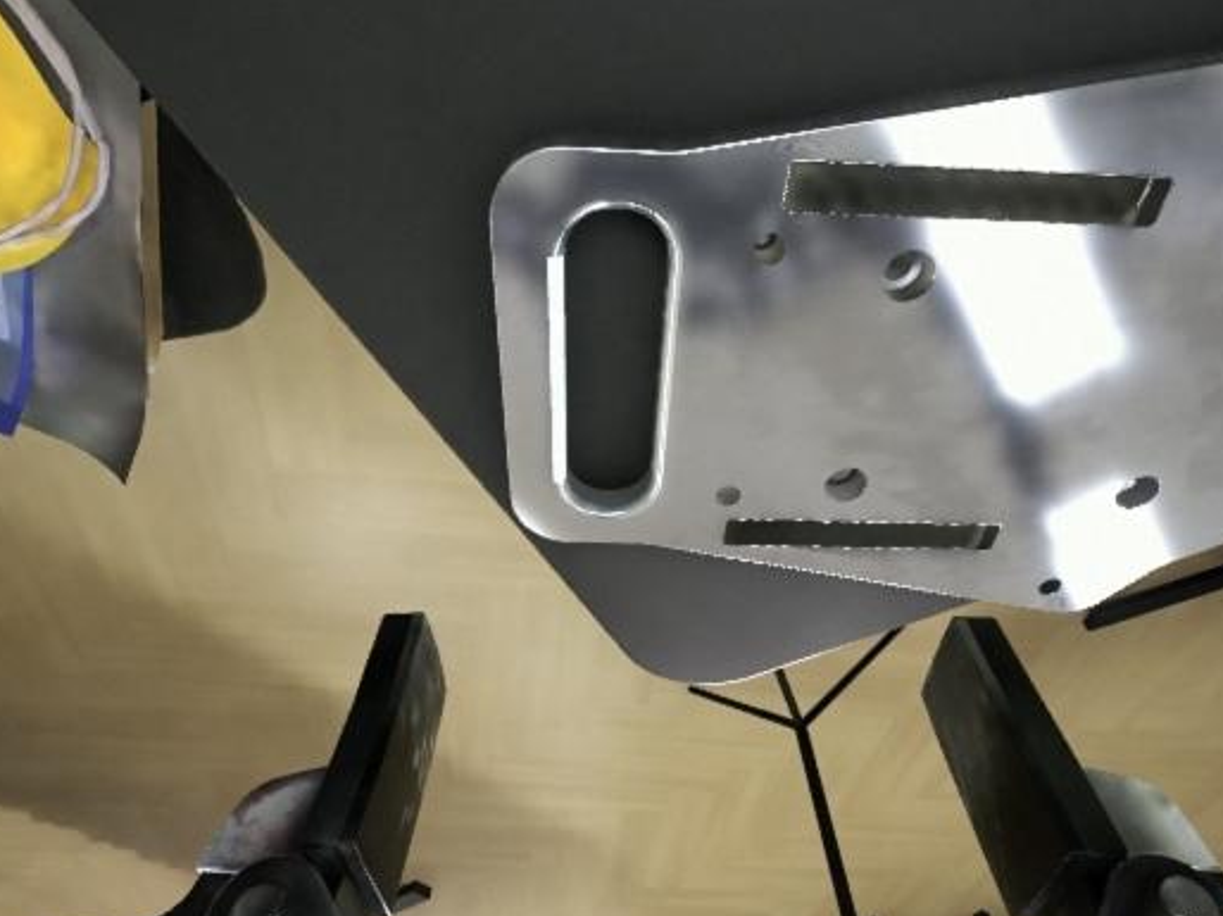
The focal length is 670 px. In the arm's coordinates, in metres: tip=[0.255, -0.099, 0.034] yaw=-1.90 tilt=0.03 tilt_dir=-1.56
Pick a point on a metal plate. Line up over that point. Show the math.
Metal plate: pixel (1186, 272)
Where the gripper would land: (654, 349)
Error right in the image ≈ 0.142 m
Error up in the image ≈ 0.030 m
Image right, in the arm's axes = (cos(yaw), sin(yaw)) = (cos(-1.90), sin(-1.90)) = (-0.323, -0.946)
Image up, in the arm's axes = (-sin(yaw), cos(yaw)) = (0.946, -0.323)
Move = error right × image right + error up × image up = 0.142 × (-0.323, -0.946) + 0.030 × (0.946, -0.323) = (-0.017, -0.144) m
Goal = tip + move = (0.255, -0.099) + (-0.017, -0.144) = (0.238, -0.243) m
Distance to move = √((-0.017)² + (-0.144)²) = 0.145 m
Lined up before the move (within 0.02 m)? 0.145 ≥ 0.02, so no
